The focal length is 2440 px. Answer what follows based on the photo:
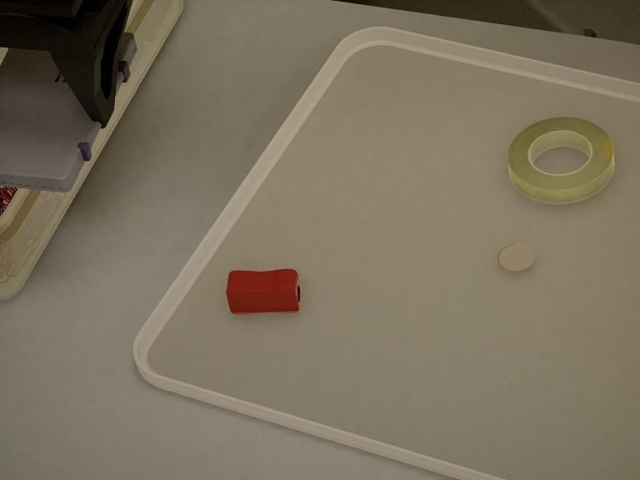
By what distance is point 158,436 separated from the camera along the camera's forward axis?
112.5cm

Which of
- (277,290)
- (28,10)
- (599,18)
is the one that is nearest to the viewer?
(28,10)

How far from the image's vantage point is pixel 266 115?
1.266 metres

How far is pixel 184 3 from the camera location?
1339mm

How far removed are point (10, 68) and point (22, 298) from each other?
113mm

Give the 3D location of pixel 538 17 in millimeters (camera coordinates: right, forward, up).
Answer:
(159, 1770, 161)

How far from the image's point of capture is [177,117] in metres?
1.275

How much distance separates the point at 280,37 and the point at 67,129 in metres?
0.189

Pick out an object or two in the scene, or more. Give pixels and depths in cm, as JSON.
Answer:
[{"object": "red sharpener", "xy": [247, 294], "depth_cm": 115.5}]

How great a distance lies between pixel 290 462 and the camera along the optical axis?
110.4 centimetres

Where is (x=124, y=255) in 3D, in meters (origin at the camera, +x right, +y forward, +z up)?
(-0.097, 1.210, -0.008)

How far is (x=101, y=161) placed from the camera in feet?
4.134

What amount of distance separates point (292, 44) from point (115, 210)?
0.470 feet

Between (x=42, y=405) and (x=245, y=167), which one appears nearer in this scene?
(x=42, y=405)

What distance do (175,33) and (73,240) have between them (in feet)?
0.513

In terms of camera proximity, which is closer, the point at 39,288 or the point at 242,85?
the point at 39,288

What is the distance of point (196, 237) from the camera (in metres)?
1.212

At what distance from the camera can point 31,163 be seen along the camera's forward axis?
1.145 metres
